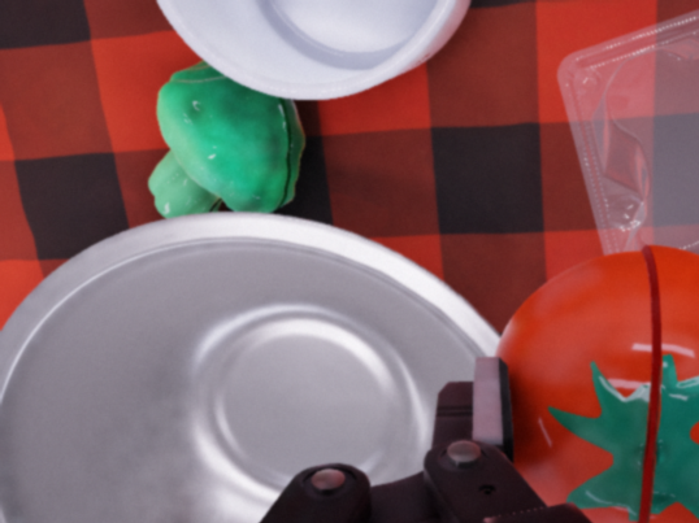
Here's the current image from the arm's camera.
Q: What's the approach-axis offset to the point at (x=263, y=440) from the fingertips in millimetres? Tell me briefly.
A: Estimated 148 millimetres.
Q: How far to the side of the end effector does the point at (x=263, y=440) lie in millimetres? Tell me briefly.
A: Roughly 120 millimetres left.
Q: How far ahead of the fingertips is the point at (x=116, y=240), measured along the gripper's pointing direction in millimetres? Tell me briefly.
A: 76 millimetres or so.
